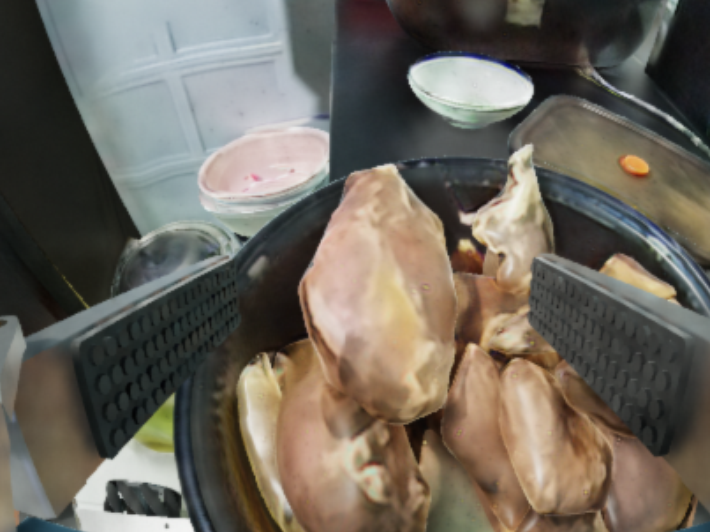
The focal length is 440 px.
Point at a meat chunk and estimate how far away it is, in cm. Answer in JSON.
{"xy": [376, 353], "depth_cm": 17.0}
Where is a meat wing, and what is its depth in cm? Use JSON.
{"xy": [525, 228], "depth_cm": 23.5}
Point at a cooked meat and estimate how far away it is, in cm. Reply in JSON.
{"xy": [568, 476], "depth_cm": 16.3}
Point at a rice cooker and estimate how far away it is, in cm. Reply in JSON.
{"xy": [494, 0], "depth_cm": 39.6}
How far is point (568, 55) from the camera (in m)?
0.468
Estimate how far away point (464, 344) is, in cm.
21.0
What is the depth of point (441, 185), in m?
0.269
